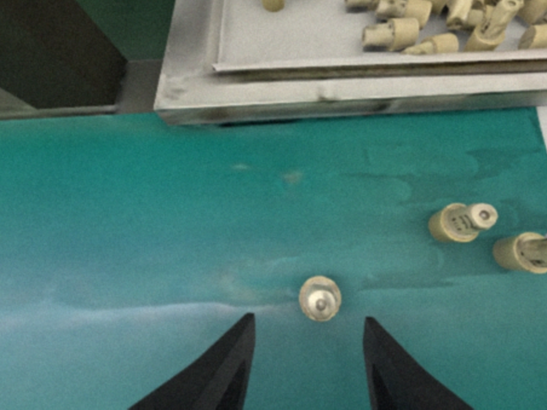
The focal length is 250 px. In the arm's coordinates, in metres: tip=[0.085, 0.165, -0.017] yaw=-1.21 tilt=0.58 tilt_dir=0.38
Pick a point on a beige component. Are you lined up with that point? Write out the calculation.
Beige component: at (410, 6)
Spot straight below the gripper: (310, 312)
Offset right in the picture ≈ 0.069 m
Offset up in the picture ≈ 0.213 m
Picture right, in the arm's axes = (cos(yaw), sin(yaw)) = (cos(-1.21), sin(-1.21)) = (0.353, -0.936)
Picture up, in the arm's axes = (-sin(yaw), cos(yaw)) = (0.936, 0.353)
Move = offset right × picture right + offset up × picture up = 0.069 × (0.353, -0.936) + 0.213 × (0.936, 0.353) = (0.224, 0.011) m
Goal = tip + move = (0.085, 0.165) + (0.224, 0.011) = (0.309, 0.176) m
Length of the move = √(0.224² + 0.011²) = 0.224 m
Lined up (within 0.02 m)? 0.224 ≥ 0.02, so no
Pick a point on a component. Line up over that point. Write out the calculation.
Component: at (439, 225)
Spot straight below the gripper: (310, 312)
Offset right in the picture ≈ 0.075 m
Offset up in the picture ≈ 0.048 m
Picture right, in the arm's axes = (cos(yaw), sin(yaw)) = (cos(-1.21), sin(-1.21)) = (0.353, -0.936)
Picture up, in the arm's axes = (-sin(yaw), cos(yaw)) = (0.936, 0.353)
Move = offset right × picture right + offset up × picture up = 0.075 × (0.353, -0.936) + 0.048 × (0.936, 0.353) = (0.071, -0.053) m
Goal = tip + move = (0.085, 0.165) + (0.071, -0.053) = (0.156, 0.112) m
Length of the move = √(0.071² + (-0.053)²) = 0.089 m
Lined up to begin with (within 0.02 m)? 0.089 ≥ 0.02, so no
